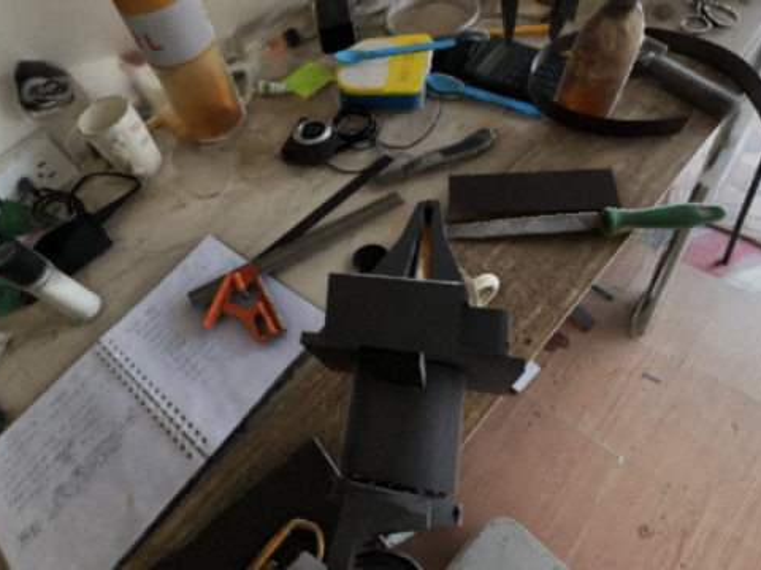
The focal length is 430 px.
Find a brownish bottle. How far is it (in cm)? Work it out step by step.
Pixel: (622, 35)
Endpoints: (574, 44), (632, 67)
Apparent size = √((632 - 574)² + (67 - 44)²) = 62 px
Actual size ≈ 7.0 cm
Distance from the camera = focal length × actual size / apparent size = 430 × 7.0 / 62 = 48.5 cm
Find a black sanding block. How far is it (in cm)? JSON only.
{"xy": [492, 197], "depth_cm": 49.6}
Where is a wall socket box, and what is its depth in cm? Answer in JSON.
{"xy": [40, 163], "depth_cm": 67.6}
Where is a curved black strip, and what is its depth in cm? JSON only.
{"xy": [569, 117], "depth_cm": 53.6}
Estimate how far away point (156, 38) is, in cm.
54.6
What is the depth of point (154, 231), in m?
0.622
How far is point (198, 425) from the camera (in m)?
0.448
